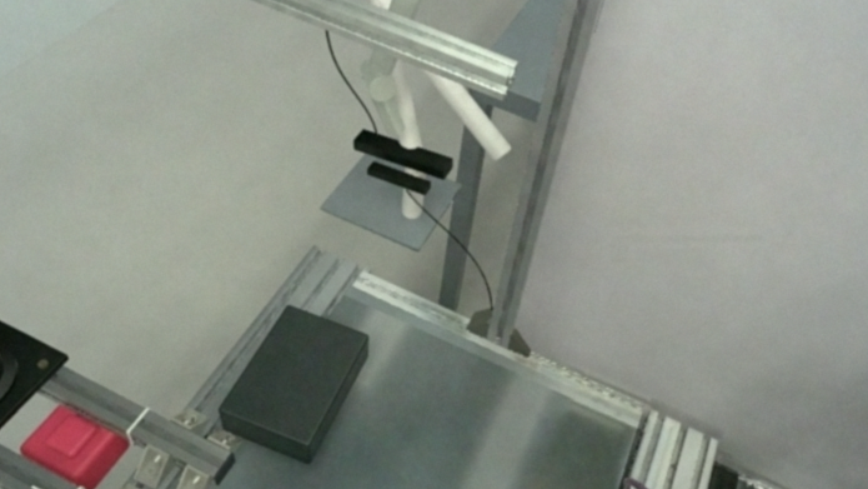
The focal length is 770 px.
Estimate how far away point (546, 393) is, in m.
0.964
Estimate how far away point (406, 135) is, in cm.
105.0
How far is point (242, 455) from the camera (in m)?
0.855
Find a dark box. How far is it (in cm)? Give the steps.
Location: (321, 349)
Edge pixels: (259, 445), (327, 319)
Size in pixels = sqrt((327 - 259)**2 + (445 - 319)**2) = 143 px
True size ~ 15.5 cm
Depth = focal length * true size / size in pixels = 770 * 15.5 / 143 = 83.5 cm
